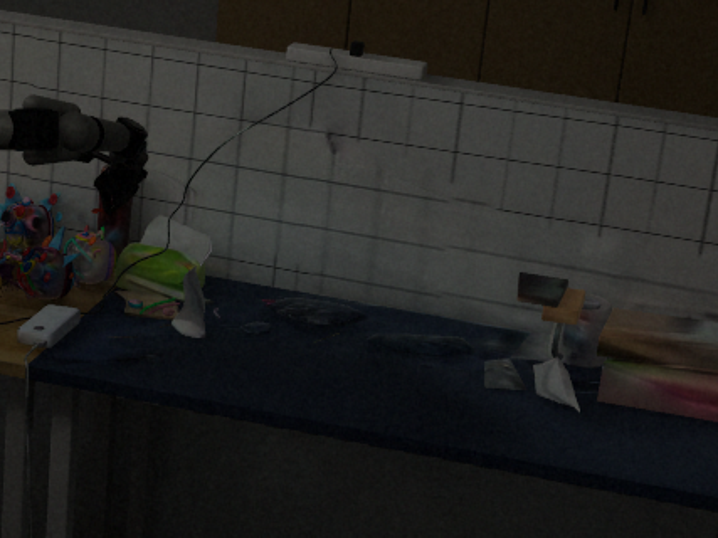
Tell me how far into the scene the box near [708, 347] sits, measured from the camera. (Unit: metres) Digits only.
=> 3.15
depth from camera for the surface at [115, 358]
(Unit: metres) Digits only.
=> 3.13
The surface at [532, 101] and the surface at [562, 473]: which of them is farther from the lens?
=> surface at [532, 101]
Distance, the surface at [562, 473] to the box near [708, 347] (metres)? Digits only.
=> 0.44
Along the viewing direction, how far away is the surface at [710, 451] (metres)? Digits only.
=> 3.02
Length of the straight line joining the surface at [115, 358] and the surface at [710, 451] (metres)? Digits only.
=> 1.08
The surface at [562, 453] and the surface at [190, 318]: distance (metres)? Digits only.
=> 0.77
